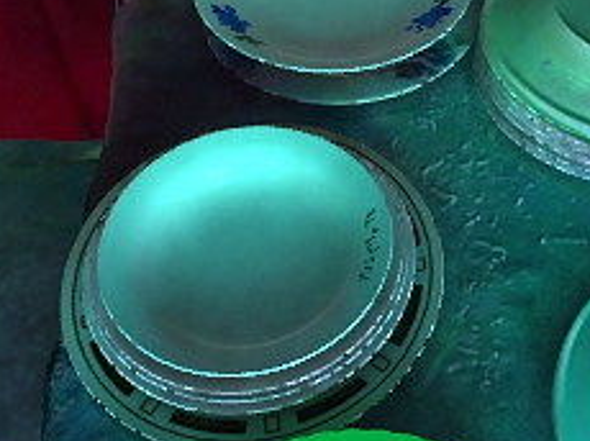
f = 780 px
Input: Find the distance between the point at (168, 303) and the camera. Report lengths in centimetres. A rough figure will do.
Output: 51 cm
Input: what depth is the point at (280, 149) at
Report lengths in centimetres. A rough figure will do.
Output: 54 cm
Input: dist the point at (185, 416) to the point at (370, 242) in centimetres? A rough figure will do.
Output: 15 cm
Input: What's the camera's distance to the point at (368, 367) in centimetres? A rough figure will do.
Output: 48 cm
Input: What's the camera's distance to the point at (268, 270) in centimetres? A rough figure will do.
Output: 52 cm
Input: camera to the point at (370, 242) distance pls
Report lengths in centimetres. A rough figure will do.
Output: 49 cm
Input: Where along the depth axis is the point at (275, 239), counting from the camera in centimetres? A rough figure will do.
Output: 54 cm
